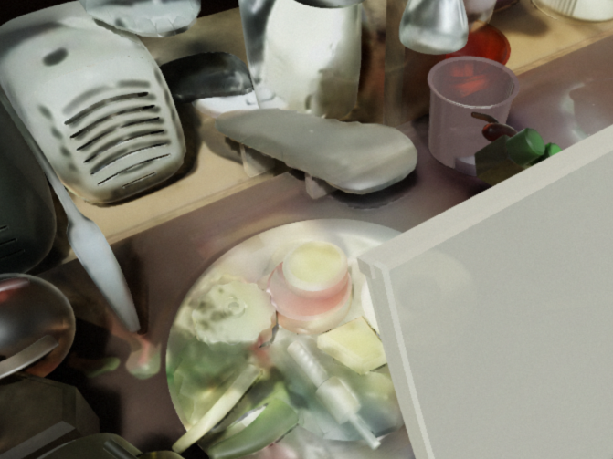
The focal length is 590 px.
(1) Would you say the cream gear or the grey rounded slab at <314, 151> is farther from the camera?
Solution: The grey rounded slab
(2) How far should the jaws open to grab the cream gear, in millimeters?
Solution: 45 mm
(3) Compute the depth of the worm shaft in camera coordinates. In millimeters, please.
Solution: 294 mm
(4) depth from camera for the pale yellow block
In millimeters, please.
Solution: 311 mm
